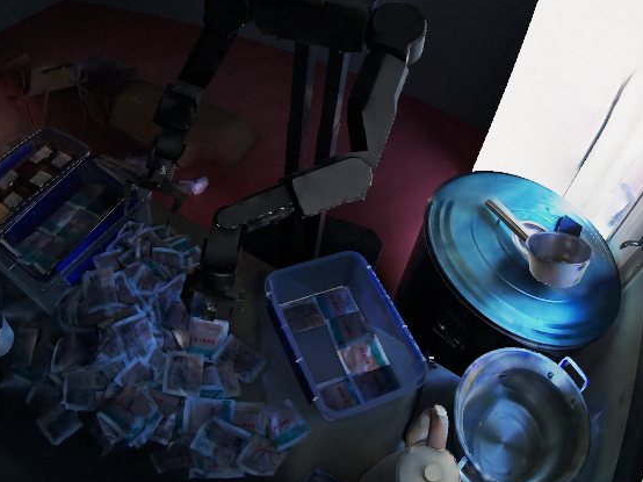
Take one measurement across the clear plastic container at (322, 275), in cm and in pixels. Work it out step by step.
True size ≈ 25.7 cm
Opposite edges: (286, 356), (394, 307)
Size in pixels = √((394 − 286)² + (356 − 307)²) = 119 px
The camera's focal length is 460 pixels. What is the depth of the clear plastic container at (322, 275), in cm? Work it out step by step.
Distance from the camera = focal length × true size / size in pixels = 460 × 25.7 / 119 = 99.3 cm
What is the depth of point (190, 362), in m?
0.99
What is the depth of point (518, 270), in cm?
110.6
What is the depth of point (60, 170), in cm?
121.8
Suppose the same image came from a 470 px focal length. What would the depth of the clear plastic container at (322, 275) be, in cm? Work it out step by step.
Distance from the camera = focal length × true size / size in pixels = 470 × 25.7 / 119 = 101.5 cm
